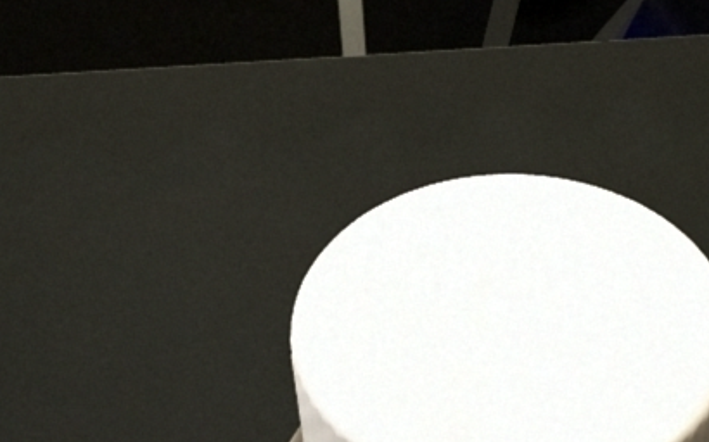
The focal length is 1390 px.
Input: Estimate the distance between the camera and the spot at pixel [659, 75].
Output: Roughly 33.2 cm
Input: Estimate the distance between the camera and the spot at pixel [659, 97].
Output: Roughly 32.6 cm
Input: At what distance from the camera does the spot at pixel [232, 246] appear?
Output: Roughly 29.5 cm
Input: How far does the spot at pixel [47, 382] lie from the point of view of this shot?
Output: Roughly 26.9 cm
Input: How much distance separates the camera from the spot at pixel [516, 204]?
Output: Roughly 13.3 cm
